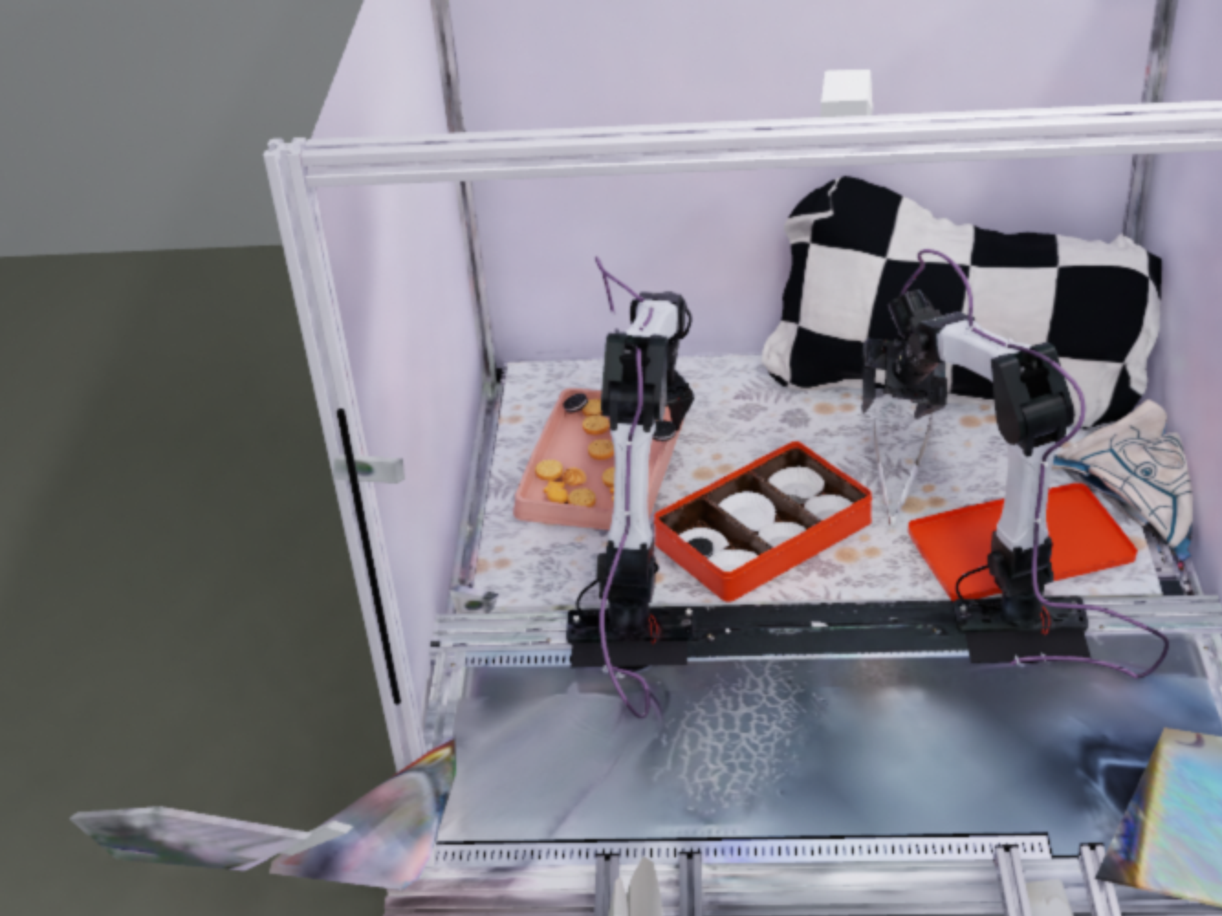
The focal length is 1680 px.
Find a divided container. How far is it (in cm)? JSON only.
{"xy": [709, 519], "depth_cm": 283.6}
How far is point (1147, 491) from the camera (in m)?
2.769
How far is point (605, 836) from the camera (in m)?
2.335
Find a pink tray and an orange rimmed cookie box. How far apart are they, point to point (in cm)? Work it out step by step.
Pink tray: at (561, 438), depth ≈ 303.3 cm
Orange rimmed cookie box: at (849, 517), depth ≈ 277.8 cm
Offset in the image plane ≈ 50.6 cm
Depth offset = 303.3 − 277.8 = 25.5 cm
Total distance = √(offset in the image plane² + depth offset²) = √(50.6² + 25.5²) = 56.7 cm
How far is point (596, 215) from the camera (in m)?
3.090
